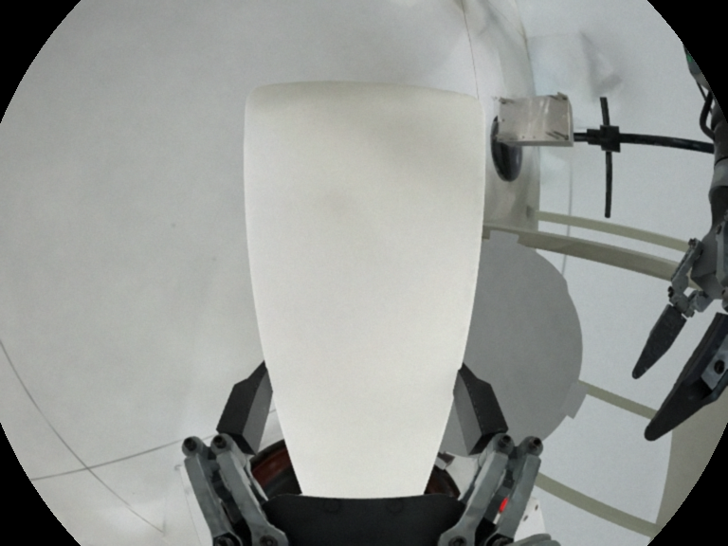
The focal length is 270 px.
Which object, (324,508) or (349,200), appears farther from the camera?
(349,200)

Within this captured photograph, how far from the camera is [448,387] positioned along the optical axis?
125 millimetres

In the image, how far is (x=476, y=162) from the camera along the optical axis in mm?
92

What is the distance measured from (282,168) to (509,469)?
152 millimetres

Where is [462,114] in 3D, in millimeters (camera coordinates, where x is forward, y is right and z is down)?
(86, 37, -60)

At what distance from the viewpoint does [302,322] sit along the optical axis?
0.371ft

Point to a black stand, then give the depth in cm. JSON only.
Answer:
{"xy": [611, 143], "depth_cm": 29.6}

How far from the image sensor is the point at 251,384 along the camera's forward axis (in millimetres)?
110

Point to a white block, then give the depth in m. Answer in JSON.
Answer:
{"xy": [364, 397], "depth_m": 0.127}

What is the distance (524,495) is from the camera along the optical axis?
54mm

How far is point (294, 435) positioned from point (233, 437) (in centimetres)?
6.0

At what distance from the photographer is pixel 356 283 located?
0.107m

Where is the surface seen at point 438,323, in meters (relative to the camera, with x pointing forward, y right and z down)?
(0.113, 0.032, 0.022)

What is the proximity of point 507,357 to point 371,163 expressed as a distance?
0.203 m

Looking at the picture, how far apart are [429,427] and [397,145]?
0.145 m

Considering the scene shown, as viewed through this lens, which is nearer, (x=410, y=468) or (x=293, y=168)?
(x=293, y=168)

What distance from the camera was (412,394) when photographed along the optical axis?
0.415 ft

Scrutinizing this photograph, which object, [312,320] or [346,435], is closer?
[312,320]

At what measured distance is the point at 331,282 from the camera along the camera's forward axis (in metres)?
0.107
